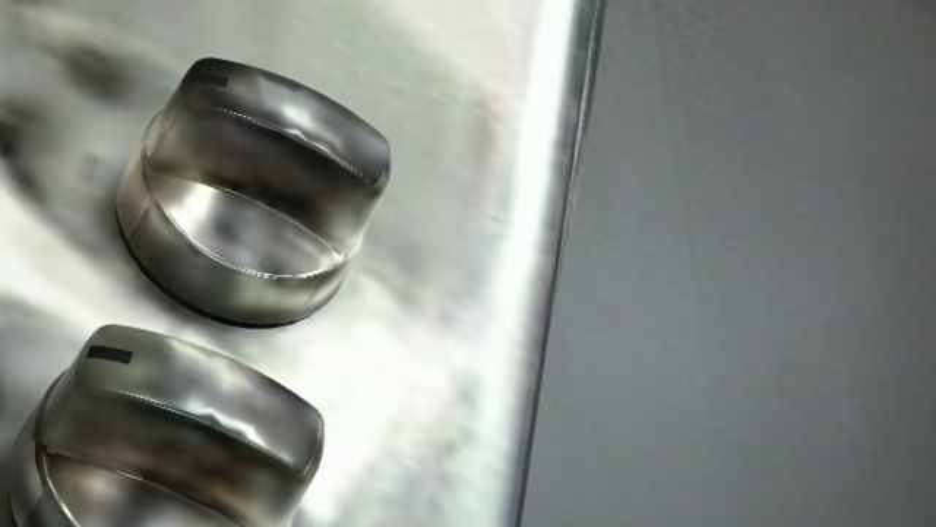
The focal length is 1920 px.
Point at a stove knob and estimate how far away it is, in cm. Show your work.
Position in the image: (240, 249)
Edges: (189, 310), (302, 84)
Apparent size = √((302 - 189)² + (310 - 84)²) = 253 px
True size ≈ 4.8 cm
Distance = focal length · true size / apparent size = 1920 · 4.8 / 253 = 36.4 cm
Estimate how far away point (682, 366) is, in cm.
162.2
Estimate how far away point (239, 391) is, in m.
0.314
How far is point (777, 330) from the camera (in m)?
1.668
